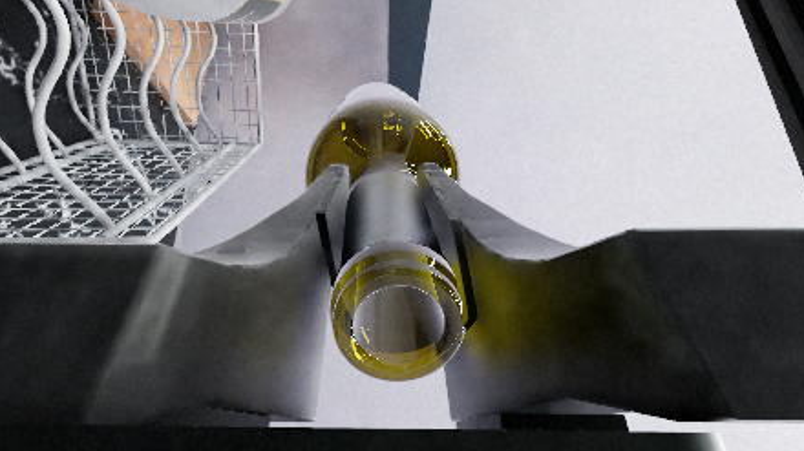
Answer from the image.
the dark grey network switch @ <412, 4> distance (gripper tips) (inches): 11.6
the white wire rack @ <39, 110> separation from fingertips (inches): 5.9
